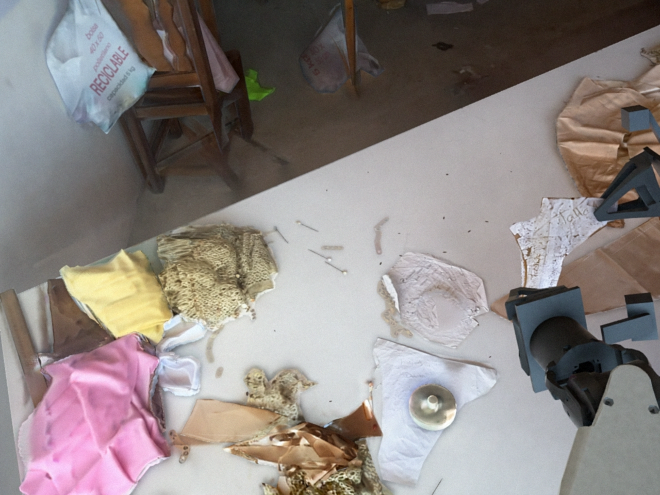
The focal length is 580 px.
Camera-to-yellow cloth at (124, 289) range?
Answer:
It's 1.001 m away.
Can you tell how far the metal weight at (433, 415) is from the camera?
Answer:
Its depth is about 0.837 m.
Which has the larger depth value, the white fabric strip at (174, 374) or the point at (542, 240)?
Answer:
The more distant is the white fabric strip at (174, 374).
Report the depth value at the point at (126, 400).
Answer:
0.886 m or so.
Which is nearer to us in this shot, the point at (380, 262) or the pink cloth at (85, 426)?
Answer:
The pink cloth at (85, 426), it seems.
What is the depth value of the point at (583, 78)?
Answer:
Approximately 1.369 m.
